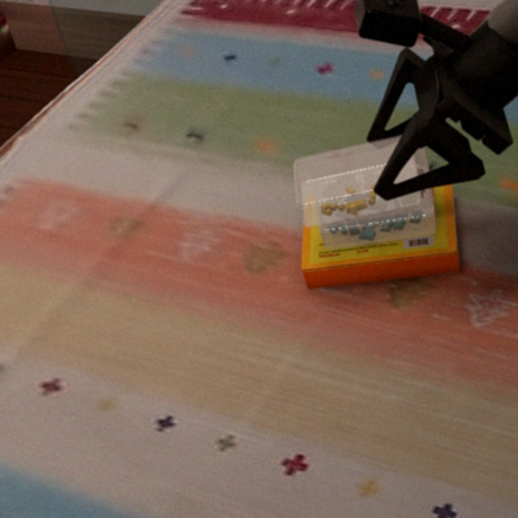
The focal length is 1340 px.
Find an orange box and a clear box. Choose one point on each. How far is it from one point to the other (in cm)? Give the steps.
Orange box: pixel (350, 259), depth ≈ 110.0 cm
Clear box: pixel (402, 230), depth ≈ 109.4 cm
Difference across the image ≈ 4.8 cm
Depth difference = 110.0 - 109.4 = 0.6 cm
Straight-line distance = √(difference across the image² + depth difference²) = √(4.8² + 0.6²) = 4.8 cm
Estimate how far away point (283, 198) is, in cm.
122.5
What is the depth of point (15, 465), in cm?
105.2
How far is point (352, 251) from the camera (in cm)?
110.7
